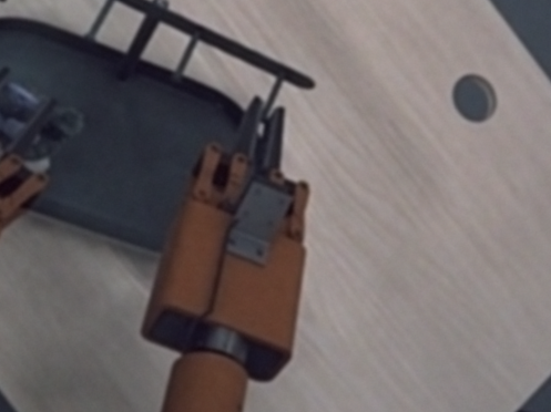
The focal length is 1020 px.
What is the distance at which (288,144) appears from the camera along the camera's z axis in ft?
3.061

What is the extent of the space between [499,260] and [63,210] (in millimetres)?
415

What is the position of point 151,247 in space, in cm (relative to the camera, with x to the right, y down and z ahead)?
(-10.6, 3.5, 87.8)

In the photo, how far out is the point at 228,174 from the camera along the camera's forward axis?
66.0 cm

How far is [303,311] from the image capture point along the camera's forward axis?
0.913m

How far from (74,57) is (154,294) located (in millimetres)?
357

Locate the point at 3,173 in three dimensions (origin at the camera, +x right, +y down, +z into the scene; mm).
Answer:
(-165, -20, 622)

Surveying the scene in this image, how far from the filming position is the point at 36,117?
66.9cm

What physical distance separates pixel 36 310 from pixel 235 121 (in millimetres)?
238

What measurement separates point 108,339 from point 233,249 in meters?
0.285

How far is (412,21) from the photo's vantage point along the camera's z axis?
994mm

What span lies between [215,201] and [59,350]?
27.3 cm

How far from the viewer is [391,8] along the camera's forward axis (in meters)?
0.989

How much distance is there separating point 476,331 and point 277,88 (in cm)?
36.2

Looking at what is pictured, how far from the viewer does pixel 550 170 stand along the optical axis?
3.331 feet

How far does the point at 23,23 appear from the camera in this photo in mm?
854

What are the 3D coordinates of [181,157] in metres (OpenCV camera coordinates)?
(-0.083, -0.043, 0.898)

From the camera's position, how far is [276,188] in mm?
617
